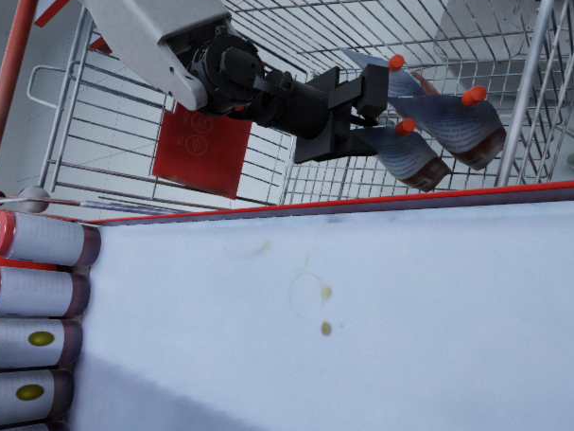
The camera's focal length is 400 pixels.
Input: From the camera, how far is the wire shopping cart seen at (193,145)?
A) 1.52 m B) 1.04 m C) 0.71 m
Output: C
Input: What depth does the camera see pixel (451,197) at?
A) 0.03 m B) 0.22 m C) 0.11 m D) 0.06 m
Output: B
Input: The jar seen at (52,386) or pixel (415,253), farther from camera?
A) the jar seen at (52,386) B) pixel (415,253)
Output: A
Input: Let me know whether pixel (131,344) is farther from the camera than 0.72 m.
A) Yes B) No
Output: B
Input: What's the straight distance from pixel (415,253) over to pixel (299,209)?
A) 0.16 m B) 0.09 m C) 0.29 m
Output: B
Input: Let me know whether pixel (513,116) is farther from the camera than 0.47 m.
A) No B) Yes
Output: A
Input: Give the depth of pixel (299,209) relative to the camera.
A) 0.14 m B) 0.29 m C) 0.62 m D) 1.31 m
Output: B
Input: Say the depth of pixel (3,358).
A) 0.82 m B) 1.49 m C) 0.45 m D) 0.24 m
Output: C
